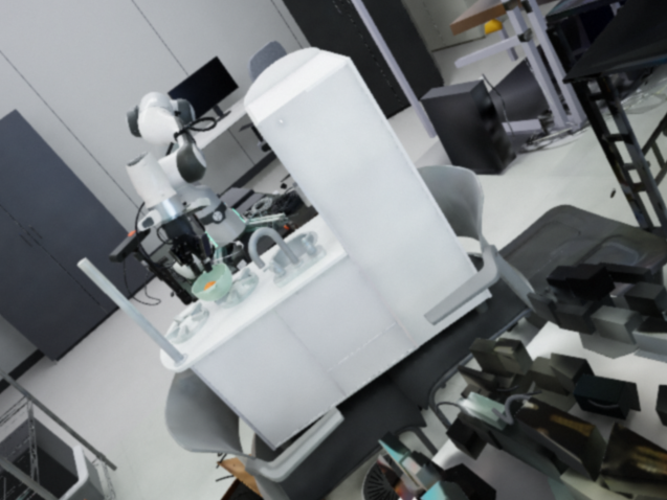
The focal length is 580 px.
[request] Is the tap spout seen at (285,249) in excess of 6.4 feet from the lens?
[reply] No
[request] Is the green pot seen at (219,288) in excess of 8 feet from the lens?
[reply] No
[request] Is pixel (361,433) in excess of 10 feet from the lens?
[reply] No
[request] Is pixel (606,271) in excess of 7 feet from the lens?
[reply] No
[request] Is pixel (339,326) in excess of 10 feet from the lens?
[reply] No
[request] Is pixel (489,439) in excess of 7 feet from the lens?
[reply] No
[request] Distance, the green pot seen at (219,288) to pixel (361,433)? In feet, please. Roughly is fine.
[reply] 2
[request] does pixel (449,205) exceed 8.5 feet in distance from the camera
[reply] No
